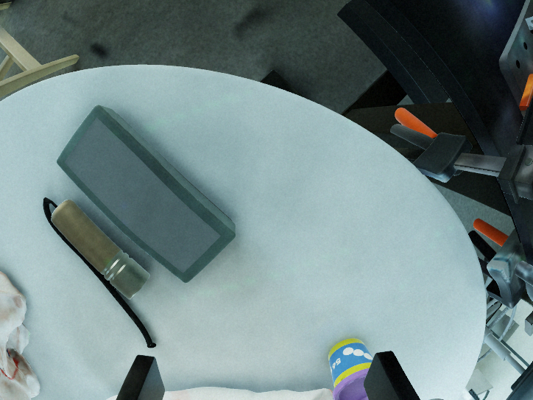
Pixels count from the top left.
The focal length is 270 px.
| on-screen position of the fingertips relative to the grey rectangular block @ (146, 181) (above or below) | below |
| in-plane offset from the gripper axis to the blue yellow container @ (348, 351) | right: 3.3 inches and down: 4.0 inches |
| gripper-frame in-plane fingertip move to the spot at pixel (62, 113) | left: 6.1 inches and up: 4.2 inches |
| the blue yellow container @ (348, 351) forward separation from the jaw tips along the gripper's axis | 3.5 inches |
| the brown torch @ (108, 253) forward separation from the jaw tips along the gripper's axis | 3.3 inches |
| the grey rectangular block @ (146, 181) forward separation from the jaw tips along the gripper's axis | 3.1 inches |
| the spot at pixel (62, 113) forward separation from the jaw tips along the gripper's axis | 4.2 inches |
